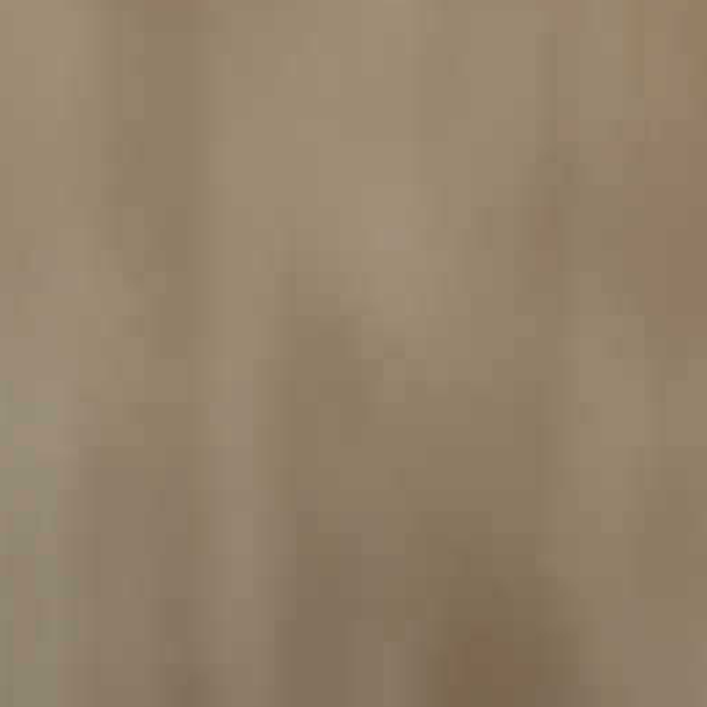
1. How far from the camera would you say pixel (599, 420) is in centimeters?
8cm.
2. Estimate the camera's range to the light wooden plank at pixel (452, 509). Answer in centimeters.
8cm.
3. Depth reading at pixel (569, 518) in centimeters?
8cm.
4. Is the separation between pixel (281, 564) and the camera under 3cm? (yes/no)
No.
